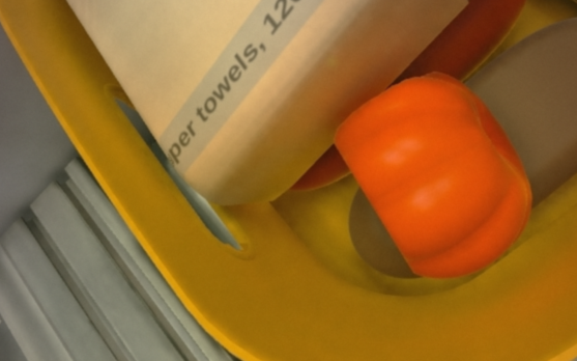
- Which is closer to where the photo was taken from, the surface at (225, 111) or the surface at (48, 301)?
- The surface at (225, 111) is nearer the lens.
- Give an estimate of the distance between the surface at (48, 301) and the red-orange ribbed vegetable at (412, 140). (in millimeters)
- Straight line: 220 millimetres.
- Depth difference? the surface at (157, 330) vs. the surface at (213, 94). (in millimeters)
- Something like 101 millimetres.
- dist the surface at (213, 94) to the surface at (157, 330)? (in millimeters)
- That's roughly 147 millimetres.
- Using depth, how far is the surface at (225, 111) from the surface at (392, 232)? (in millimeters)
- About 56 millimetres.
